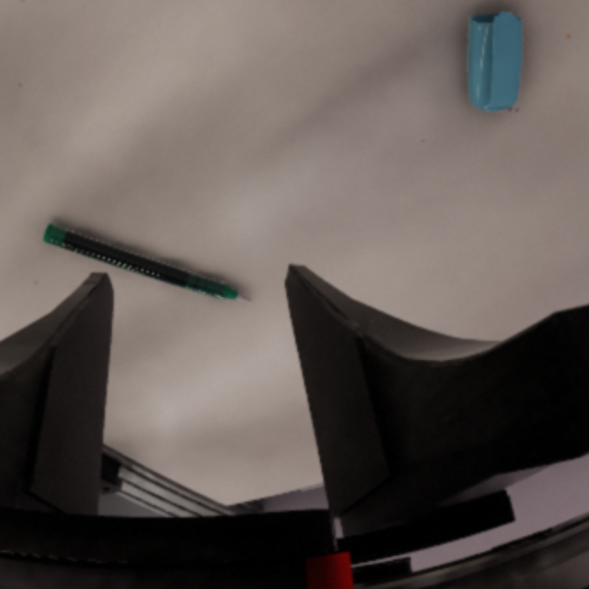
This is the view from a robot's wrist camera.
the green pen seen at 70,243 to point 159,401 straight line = 174 millimetres
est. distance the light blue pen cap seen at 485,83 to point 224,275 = 173 millimetres
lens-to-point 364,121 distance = 220 millimetres
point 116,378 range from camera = 365 millimetres
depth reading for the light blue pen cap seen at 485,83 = 194 millimetres
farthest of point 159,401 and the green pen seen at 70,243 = point 159,401
